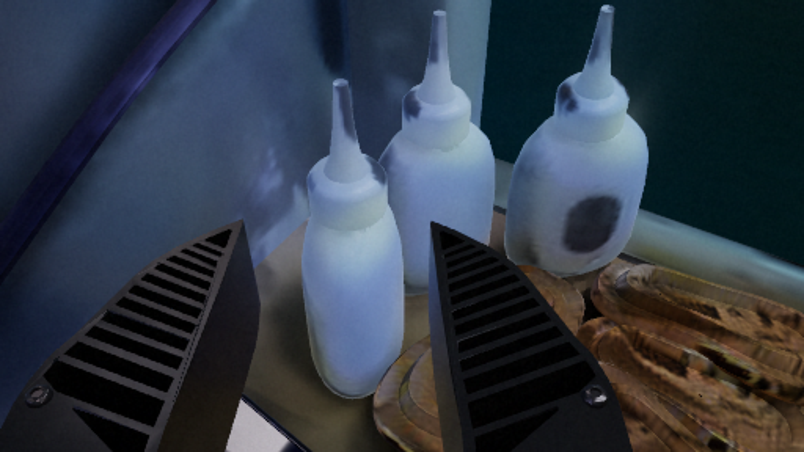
forward end effector travel left to the cable at (x=160, y=46) - 5.9 centimetres
gripper tip distance to the white bottle at (x=354, y=313) - 4.9 centimetres
TCP approach distance the sole at (x=757, y=327) - 4.8 centimetres
L/R offset from the jaws to the spot at pixel (x=314, y=178) - left by 1.1 centimetres
